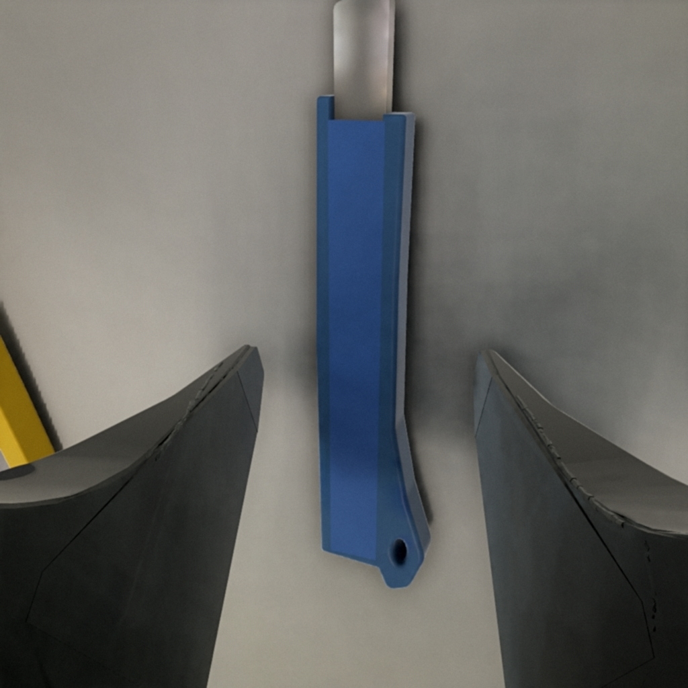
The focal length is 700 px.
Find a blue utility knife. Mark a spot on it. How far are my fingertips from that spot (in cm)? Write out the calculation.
Where the fingertips would meet: at (364, 341), depth ≈ 14.5 cm
Blue utility knife: at (371, 386), depth ≈ 15.2 cm
Ahead = object depth − fingertip depth = 15.2 − 14.5 = 0.7 cm
Right of the fingertips ≈ 0.2 cm
Down from the fingertips ≈ 1.0 cm
Total distance = √(ahead² + right² + down²) = √(0.7² + 0.2² + 1.0²) = 1.2 cm
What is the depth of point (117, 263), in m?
0.181
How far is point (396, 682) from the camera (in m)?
0.199
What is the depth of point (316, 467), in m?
0.182
